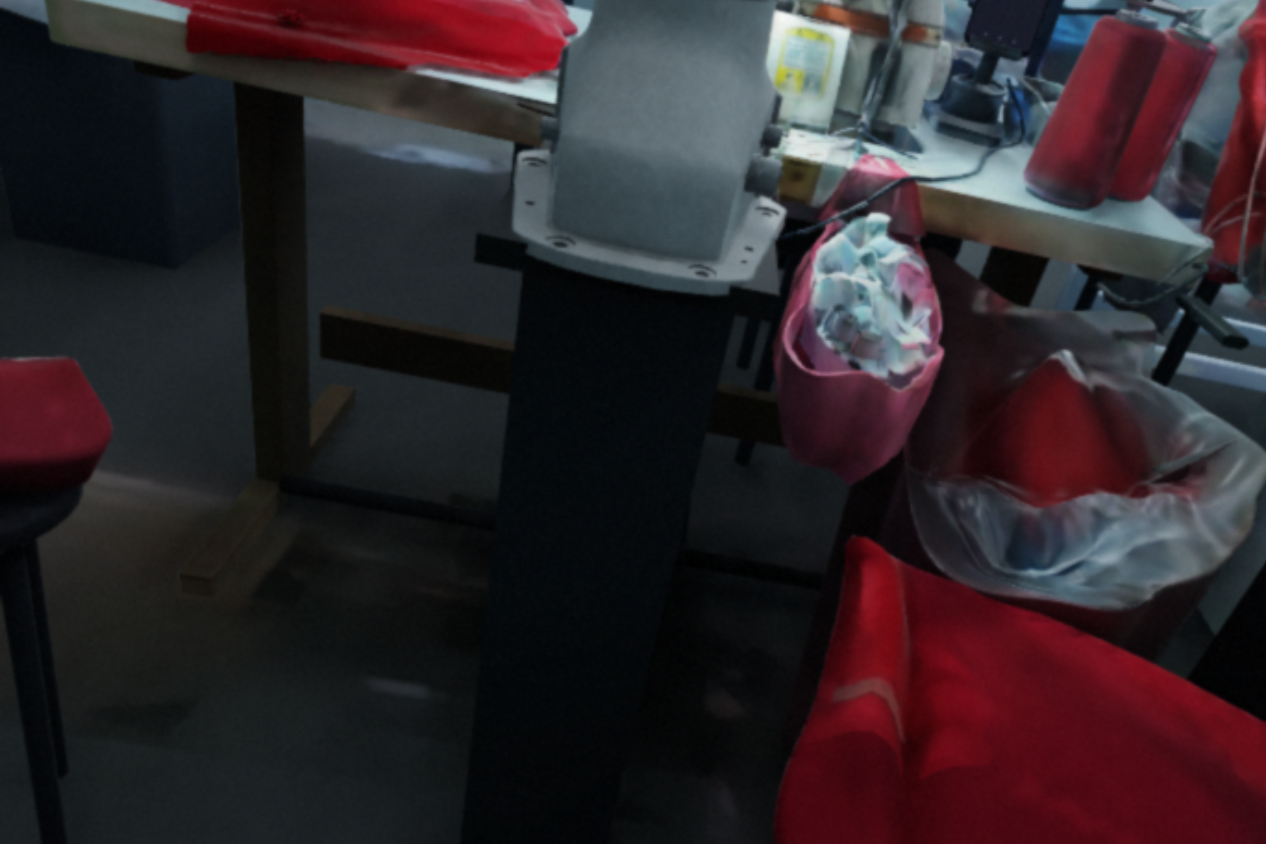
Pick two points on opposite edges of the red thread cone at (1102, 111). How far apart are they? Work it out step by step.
Real size ~ 7.1 cm
Edges: (1060, 94), (1134, 124)
Size in the image = sqrt((1134 - 1060)**2 + (124 - 94)**2) = 80 px
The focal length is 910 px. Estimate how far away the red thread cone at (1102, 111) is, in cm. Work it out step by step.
Depth = focal length * real size / size in the image = 910 * 7.1 / 80 = 80.8 cm
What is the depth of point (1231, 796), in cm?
60.4
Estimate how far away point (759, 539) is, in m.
1.53
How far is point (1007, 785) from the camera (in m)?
0.56
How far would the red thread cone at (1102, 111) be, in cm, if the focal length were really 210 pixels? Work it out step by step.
Depth = focal length * real size / size in the image = 210 * 7.1 / 80 = 18.6 cm
